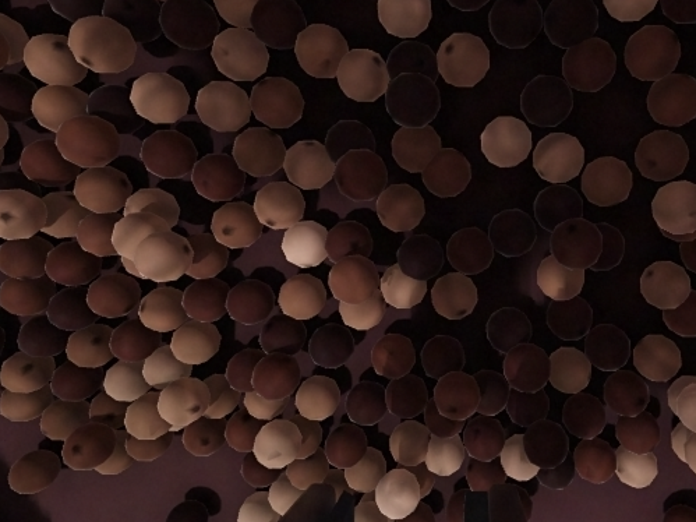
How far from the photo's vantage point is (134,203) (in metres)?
0.09

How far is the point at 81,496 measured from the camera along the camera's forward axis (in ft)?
0.42

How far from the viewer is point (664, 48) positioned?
0.186 ft

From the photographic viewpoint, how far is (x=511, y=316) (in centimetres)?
7.9

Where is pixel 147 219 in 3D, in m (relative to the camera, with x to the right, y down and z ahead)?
(-0.027, -0.007, 0.086)

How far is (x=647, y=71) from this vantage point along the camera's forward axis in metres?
0.06

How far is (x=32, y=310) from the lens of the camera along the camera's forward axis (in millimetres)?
105

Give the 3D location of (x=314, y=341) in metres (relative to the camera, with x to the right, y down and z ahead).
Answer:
(-0.003, 0.013, 0.091)

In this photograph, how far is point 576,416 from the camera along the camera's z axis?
0.08m

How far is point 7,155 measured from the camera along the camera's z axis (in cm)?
10.3

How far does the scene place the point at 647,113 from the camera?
0.219ft

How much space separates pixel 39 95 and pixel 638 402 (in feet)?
0.35

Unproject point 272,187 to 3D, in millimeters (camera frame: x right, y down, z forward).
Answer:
(-10, -12, 84)
